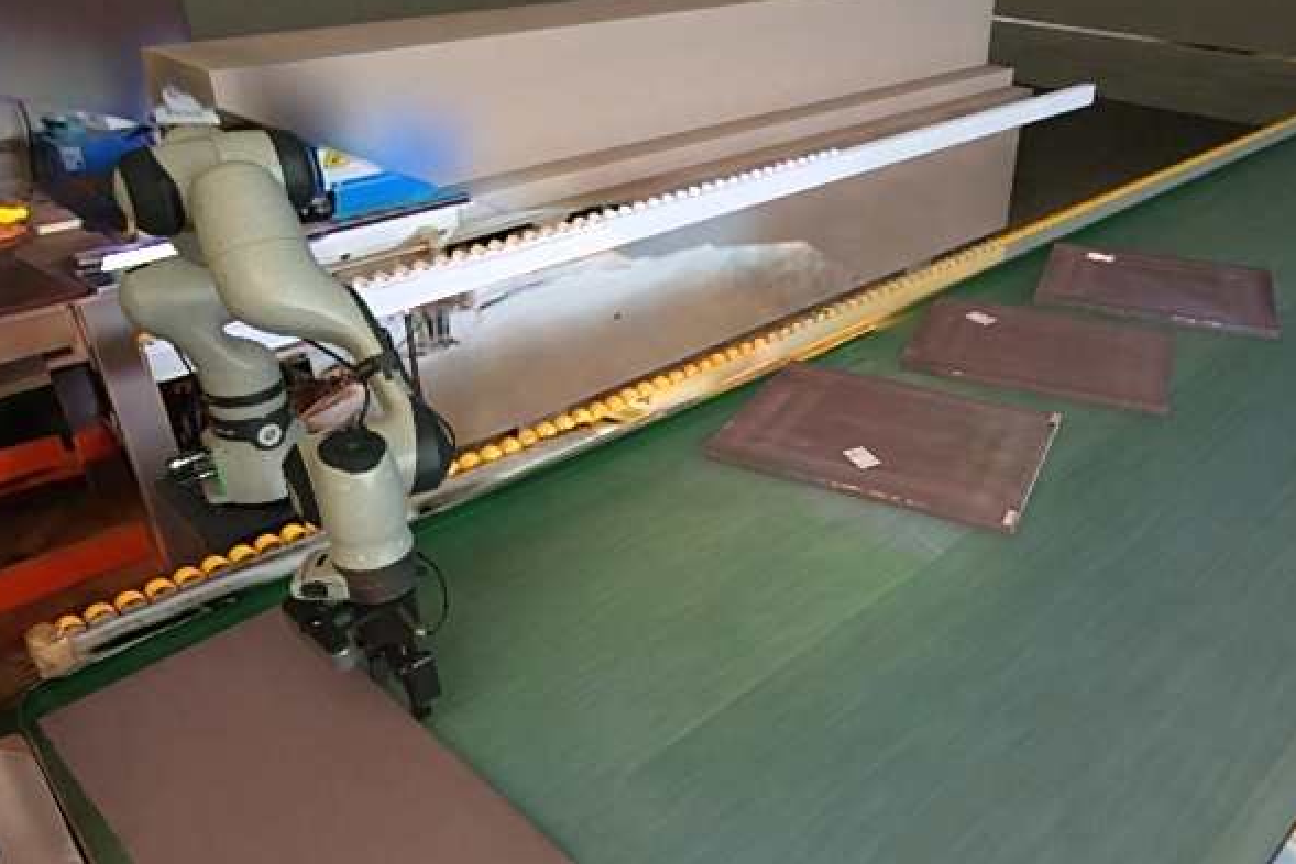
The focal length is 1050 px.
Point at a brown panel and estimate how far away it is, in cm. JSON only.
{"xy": [991, 475], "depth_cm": 172.0}
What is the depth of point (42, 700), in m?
1.284
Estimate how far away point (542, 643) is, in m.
1.383
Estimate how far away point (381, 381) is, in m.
1.215
